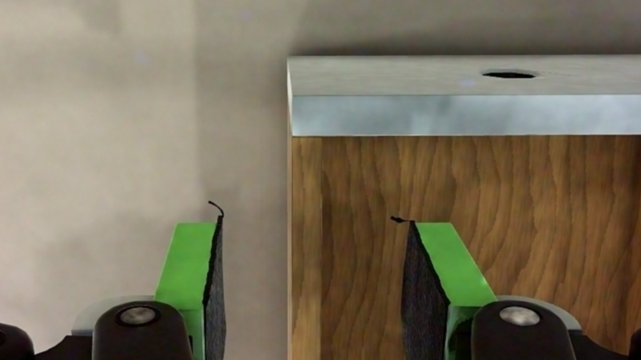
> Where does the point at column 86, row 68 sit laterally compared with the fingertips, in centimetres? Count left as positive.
+5.5
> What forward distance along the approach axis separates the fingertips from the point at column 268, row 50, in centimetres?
5.9
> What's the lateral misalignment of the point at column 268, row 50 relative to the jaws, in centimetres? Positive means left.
+0.9
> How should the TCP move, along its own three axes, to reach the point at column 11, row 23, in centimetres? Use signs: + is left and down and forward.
+7.3, -4.1, +5.8
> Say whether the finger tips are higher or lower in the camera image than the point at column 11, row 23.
lower
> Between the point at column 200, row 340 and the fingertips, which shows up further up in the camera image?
the fingertips
